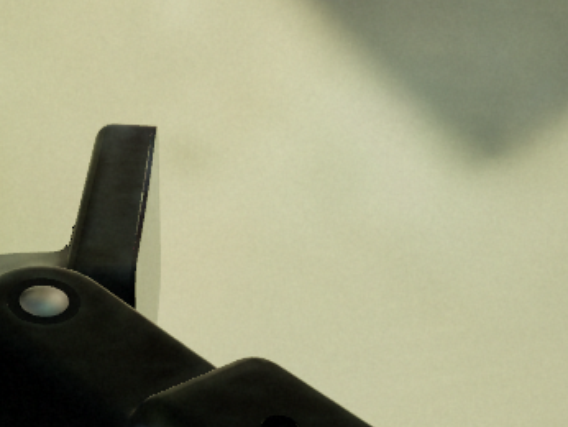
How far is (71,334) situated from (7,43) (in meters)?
0.22

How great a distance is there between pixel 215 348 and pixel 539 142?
9.8cm

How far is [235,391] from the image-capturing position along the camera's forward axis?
9.7 cm

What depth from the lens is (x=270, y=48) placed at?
32.1cm

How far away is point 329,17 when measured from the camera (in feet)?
1.04

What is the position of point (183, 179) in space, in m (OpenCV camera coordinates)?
(-0.025, -0.008, 0.336)

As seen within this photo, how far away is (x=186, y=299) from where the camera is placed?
0.35 meters

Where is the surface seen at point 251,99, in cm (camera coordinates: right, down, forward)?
(-0.8, -2.7, 32.7)

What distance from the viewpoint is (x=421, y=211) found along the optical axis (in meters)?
0.34

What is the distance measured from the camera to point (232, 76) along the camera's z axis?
12.76 inches

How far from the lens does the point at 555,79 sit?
12.79 inches

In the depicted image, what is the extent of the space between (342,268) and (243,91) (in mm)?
54

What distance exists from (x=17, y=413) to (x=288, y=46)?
21.6 centimetres

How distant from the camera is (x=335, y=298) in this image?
352 mm

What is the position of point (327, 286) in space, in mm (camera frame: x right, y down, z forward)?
(11, 18, 350)

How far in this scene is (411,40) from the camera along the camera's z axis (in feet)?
1.05

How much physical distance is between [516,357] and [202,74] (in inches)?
4.38
